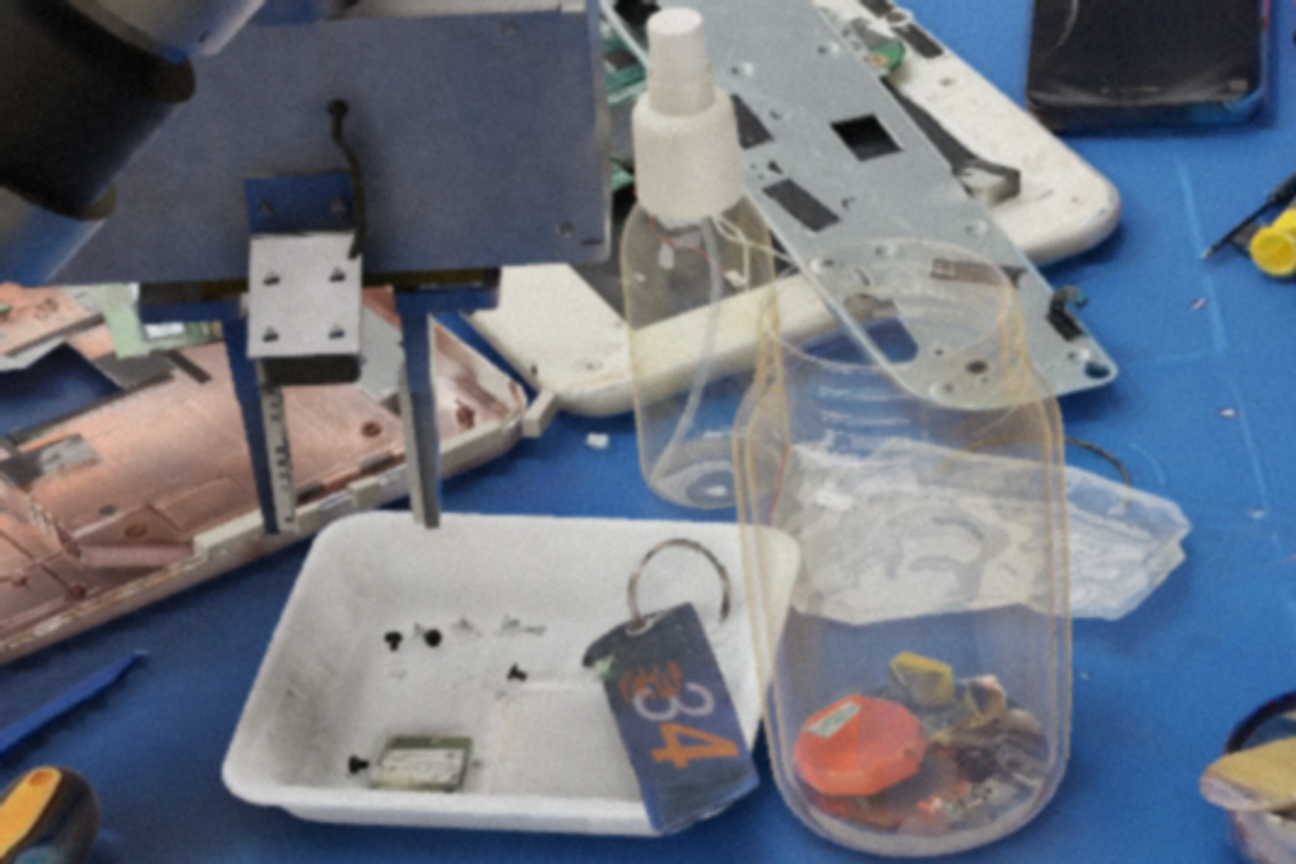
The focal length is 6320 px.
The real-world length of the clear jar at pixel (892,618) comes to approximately 0.15 metres.
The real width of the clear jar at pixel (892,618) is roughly 0.08 metres.
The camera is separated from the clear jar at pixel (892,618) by 1.50 metres.
